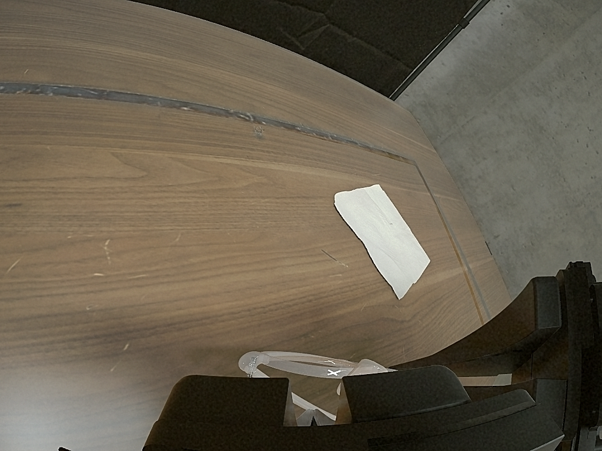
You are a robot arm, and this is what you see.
### How far back from the lens is the white tissue at (400, 266)? In cm, please.
39.9 cm

### What is the distance between the camera and the clear glasses at (341, 368)? In cm, please.
11.2 cm

### What depth does the camera see the surface at (18, 382) at? In cm, please.
11.1 cm

### is the surface at (534, 171) nearer to camera compared to the surface at (140, 217)
True or false?
False

### Work out how far the white tissue at (400, 266) is from the clear glasses at (341, 368). In cm, please.
31.0 cm

